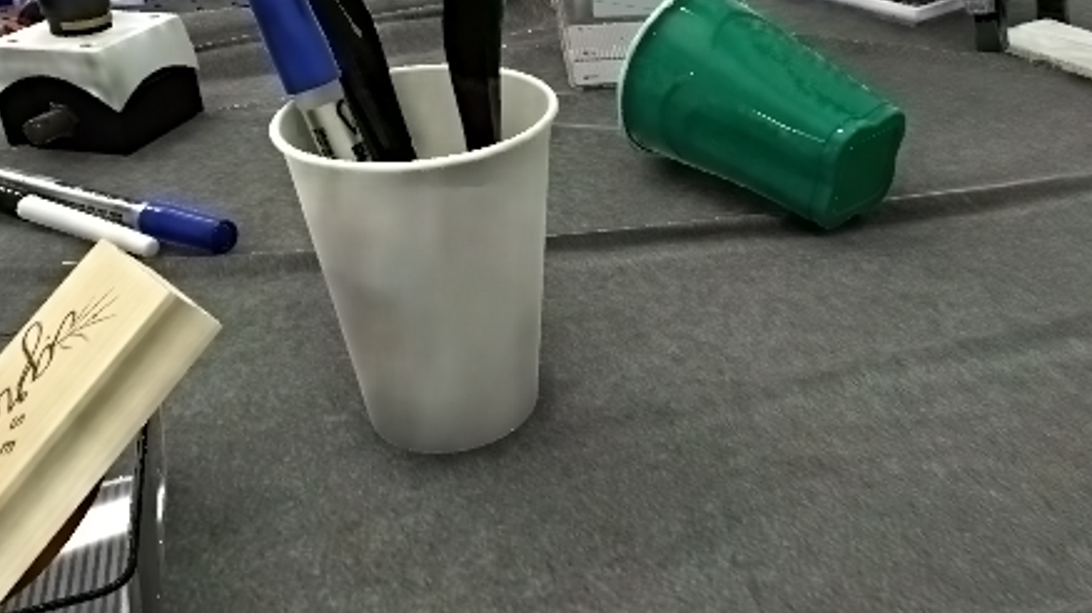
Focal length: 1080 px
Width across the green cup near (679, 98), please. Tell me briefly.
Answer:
Around 3.1 in across.
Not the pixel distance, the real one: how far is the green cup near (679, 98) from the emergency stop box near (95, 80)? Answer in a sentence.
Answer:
They're about 12.5 in apart.
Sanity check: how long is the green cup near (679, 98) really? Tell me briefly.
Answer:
Roughly 5.5 in at its longest.
